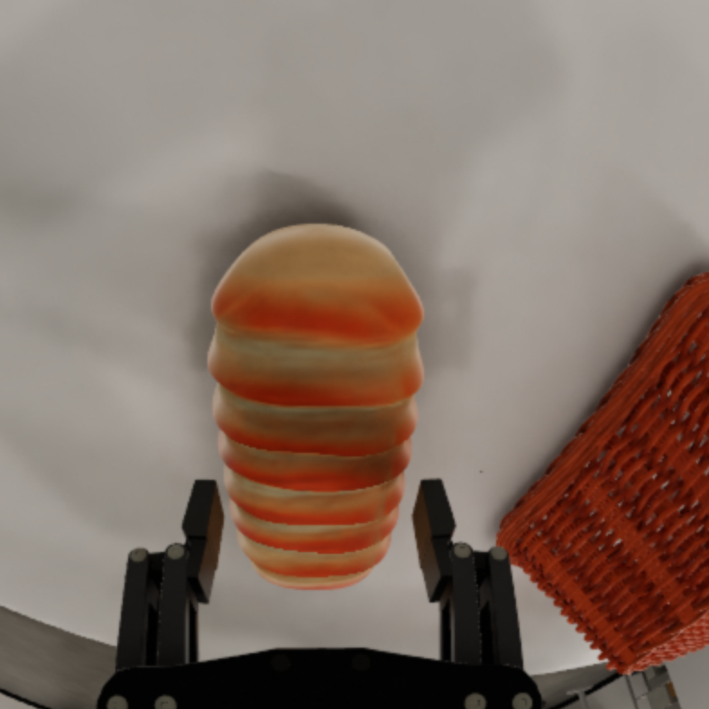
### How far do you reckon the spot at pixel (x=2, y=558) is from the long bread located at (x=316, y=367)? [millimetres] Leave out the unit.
302

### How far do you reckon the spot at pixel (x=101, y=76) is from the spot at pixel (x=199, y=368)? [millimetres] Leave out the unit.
108

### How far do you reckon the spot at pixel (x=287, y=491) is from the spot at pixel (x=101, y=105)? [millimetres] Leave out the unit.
134

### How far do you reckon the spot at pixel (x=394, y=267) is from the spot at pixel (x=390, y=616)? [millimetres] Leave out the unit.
249

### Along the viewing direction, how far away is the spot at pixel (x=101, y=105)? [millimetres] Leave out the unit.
96

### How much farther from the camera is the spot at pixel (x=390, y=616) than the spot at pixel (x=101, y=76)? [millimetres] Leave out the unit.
157

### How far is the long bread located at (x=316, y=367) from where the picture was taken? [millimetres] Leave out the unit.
99

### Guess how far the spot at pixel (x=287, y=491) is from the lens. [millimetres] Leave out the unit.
119

